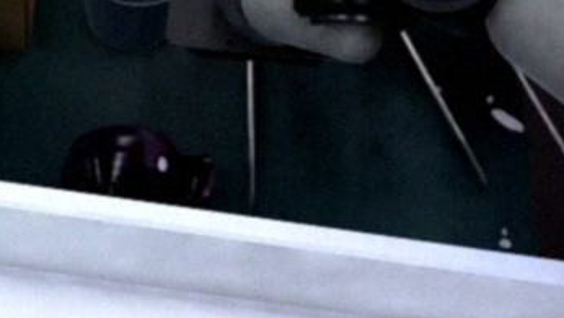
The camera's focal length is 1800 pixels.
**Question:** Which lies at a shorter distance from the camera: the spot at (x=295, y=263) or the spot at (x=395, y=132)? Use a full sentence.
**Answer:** For the spot at (x=295, y=263) versus the spot at (x=395, y=132), closer to the camera is the spot at (x=295, y=263).

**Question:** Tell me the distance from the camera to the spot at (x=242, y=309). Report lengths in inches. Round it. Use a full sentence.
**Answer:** The estimated depth of the spot at (x=242, y=309) from the camera is 31 inches.

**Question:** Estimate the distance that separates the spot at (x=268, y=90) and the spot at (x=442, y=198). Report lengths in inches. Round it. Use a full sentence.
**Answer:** Measured point to point, the spot at (x=268, y=90) and the spot at (x=442, y=198) are 5 inches apart.

